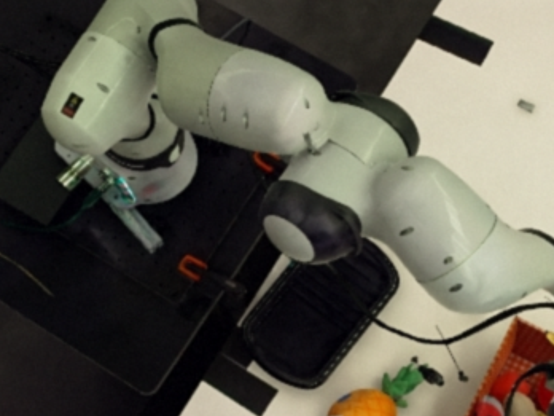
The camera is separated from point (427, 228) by 1.13 m.
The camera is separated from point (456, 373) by 1.63 m.
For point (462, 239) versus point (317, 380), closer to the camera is point (462, 239).
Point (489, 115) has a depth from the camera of 1.77 m.
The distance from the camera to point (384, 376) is 1.61 m.
